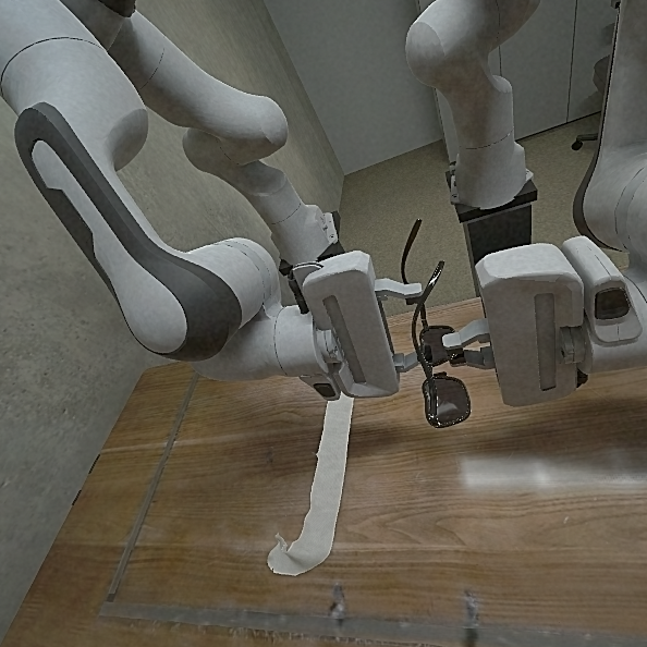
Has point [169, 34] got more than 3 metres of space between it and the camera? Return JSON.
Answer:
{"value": false}
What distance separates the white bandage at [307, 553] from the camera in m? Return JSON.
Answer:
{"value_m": 0.467}
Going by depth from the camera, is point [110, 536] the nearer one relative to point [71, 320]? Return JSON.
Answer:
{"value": true}
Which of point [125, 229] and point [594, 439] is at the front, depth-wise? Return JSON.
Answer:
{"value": "point [125, 229]"}
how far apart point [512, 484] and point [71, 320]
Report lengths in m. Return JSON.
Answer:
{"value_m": 0.977}
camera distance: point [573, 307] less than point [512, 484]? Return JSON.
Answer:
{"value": true}
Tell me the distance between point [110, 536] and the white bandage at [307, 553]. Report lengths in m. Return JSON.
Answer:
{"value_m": 0.447}
